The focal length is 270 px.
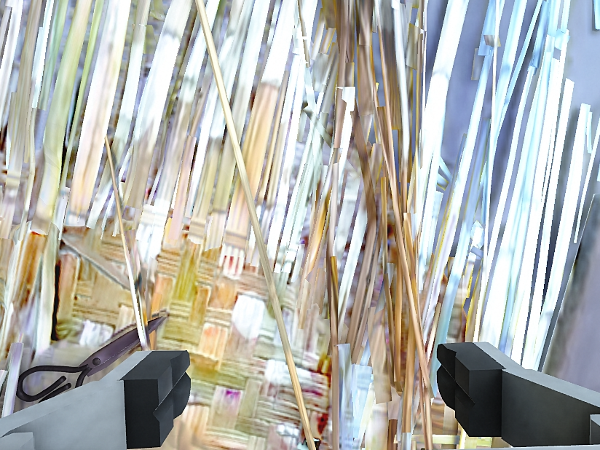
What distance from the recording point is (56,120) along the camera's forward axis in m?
0.288

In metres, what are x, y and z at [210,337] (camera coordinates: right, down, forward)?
(-0.101, 0.128, 0.311)

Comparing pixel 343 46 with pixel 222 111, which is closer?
pixel 343 46

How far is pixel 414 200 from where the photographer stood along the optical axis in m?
0.264

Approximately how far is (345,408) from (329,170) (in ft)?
0.847

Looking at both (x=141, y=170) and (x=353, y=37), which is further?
(x=141, y=170)

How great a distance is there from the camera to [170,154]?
297 millimetres

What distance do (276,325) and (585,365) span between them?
1.114 ft

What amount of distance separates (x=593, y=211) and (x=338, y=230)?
283 millimetres

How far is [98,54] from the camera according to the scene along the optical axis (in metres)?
0.289

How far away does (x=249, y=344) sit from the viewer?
0.310 m

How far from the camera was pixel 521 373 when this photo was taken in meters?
0.063

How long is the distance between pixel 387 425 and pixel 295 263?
0.207 metres

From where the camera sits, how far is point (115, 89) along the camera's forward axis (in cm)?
29.2

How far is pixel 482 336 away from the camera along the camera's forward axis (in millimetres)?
281

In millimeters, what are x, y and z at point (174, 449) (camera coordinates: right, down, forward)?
(-142, 255, 315)
